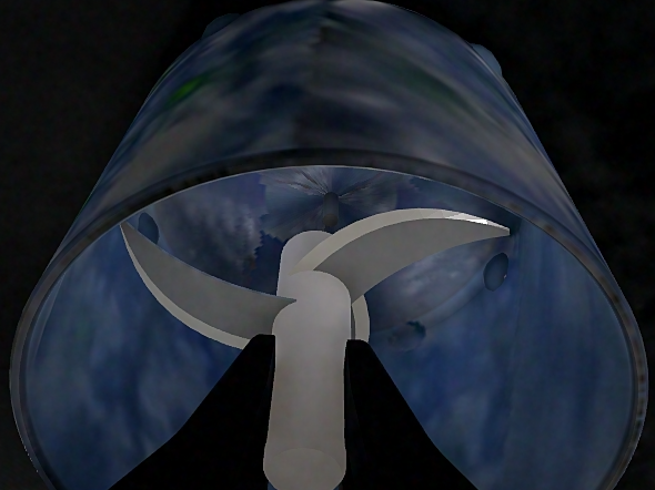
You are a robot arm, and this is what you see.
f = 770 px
Out of the point at <352, 367> and the point at <533, 418>, which is closer in? Answer: the point at <352, 367>
From this vantage point, how far off is the point at <318, 172>? Answer: 0.16 meters
How far does the camera sit from the point at <79, 419>? Answer: 0.12 meters
Depth reading at the point at <456, 69>? Answer: 0.12 meters
Okay, how far behind the point at <402, 421> does the point at <432, 408> sit? Answer: 0.08 meters
Straight-line distance, the point at <432, 408> to the point at <352, 367>? Answer: 0.07 meters
